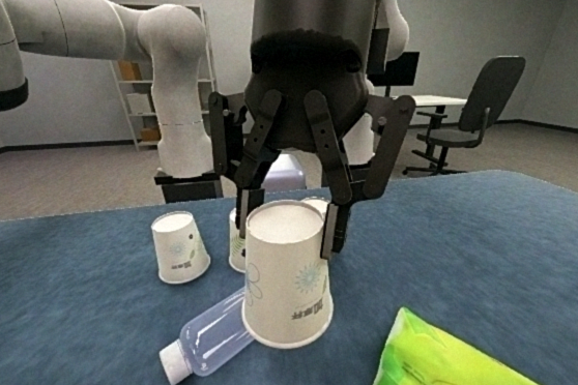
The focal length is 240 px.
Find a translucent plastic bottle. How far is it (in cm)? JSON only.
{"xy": [230, 332], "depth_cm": 23.5}
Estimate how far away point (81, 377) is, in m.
0.241
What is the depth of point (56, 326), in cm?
29.0
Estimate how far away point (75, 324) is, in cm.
29.2
